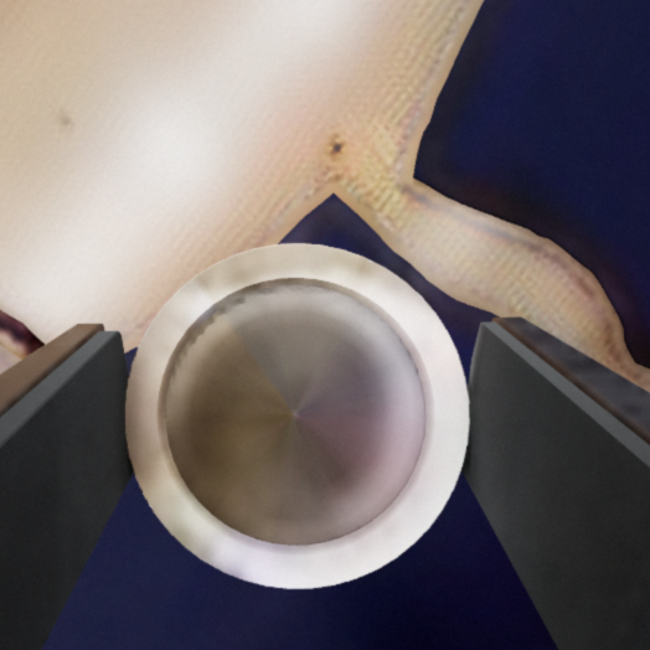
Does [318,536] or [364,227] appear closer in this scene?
[318,536]

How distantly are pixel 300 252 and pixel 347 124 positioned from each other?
0.165 meters

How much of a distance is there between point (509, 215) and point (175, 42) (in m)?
0.165

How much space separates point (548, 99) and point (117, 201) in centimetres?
19.0

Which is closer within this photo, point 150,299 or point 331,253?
point 331,253

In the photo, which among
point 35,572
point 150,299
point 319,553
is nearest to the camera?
point 35,572

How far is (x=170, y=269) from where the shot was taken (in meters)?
0.206

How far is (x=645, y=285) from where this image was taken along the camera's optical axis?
0.708 feet

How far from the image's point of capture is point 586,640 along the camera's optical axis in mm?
43

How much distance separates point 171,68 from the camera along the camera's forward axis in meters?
0.218

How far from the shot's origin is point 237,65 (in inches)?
8.67

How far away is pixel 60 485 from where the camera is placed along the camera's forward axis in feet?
0.154

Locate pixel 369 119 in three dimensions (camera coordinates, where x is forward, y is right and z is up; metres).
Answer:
(0.221, 0.017, 0.088)

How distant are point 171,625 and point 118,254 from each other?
164 millimetres

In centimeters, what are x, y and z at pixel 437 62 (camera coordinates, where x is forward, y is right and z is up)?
(22.6, 4.7, 11.1)

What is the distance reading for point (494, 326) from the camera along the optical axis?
68mm

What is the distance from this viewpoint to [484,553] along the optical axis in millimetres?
193
